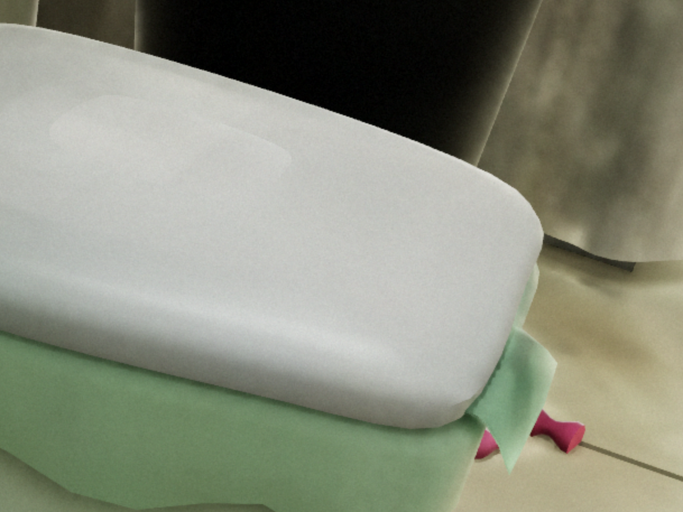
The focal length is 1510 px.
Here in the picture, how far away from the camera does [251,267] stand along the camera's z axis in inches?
19.94

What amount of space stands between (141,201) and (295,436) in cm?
10.4

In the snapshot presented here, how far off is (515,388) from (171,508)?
0.126m

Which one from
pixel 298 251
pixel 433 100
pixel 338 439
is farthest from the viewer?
pixel 433 100

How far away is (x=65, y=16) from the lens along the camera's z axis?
133.6 centimetres

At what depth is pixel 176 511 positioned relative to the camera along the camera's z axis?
0.517 metres

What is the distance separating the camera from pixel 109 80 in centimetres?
61.4

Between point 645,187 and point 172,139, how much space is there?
0.716 metres

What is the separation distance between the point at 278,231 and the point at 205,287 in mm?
45

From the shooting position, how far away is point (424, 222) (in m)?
0.565

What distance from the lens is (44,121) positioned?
0.566 metres

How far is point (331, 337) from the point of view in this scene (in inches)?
19.17

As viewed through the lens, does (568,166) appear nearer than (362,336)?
No

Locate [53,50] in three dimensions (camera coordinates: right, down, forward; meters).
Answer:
(-0.121, -0.086, 0.633)

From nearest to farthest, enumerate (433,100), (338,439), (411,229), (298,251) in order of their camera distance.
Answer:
(338,439)
(298,251)
(411,229)
(433,100)

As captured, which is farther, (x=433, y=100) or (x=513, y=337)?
(x=433, y=100)

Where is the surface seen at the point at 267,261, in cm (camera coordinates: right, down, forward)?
(-2.5, 0.2, 51.0)

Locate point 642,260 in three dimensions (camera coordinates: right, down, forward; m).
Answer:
(0.250, 0.004, 1.256)

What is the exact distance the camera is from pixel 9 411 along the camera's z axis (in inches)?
19.63

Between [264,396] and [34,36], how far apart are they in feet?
0.797

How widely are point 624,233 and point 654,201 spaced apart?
0.036 meters

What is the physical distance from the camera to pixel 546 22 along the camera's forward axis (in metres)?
1.209

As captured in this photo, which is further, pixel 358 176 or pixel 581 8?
pixel 581 8
